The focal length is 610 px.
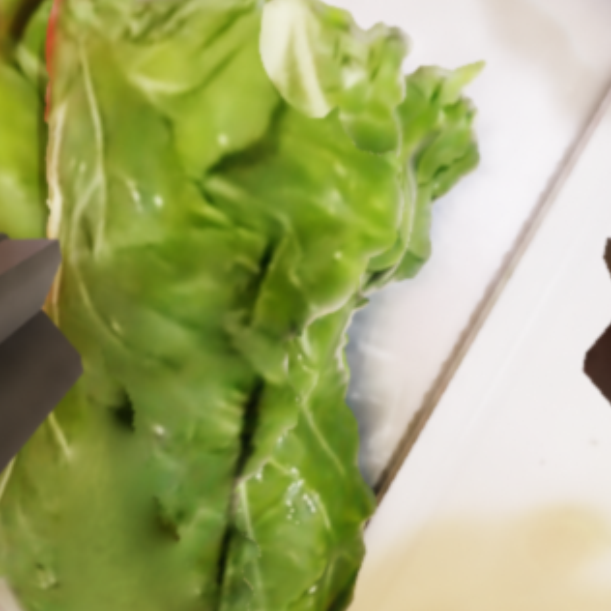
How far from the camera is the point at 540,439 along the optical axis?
247 mm

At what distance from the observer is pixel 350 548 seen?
0.833 feet

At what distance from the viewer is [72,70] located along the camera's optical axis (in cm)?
16.7

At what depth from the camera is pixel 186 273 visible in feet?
0.59

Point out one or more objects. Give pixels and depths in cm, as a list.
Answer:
- large green leafy vegetable (238, 267): 18.0 cm

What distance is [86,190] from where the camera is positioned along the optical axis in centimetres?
17.5

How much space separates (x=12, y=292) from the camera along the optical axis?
0.08 m

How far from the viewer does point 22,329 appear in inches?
3.45

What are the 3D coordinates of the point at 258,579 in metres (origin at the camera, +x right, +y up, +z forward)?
(-0.019, -0.112, 0.242)

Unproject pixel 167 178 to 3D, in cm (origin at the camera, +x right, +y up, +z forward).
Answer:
(-3.7, 3.3, 17.0)

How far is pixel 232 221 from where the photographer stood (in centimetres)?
17.5
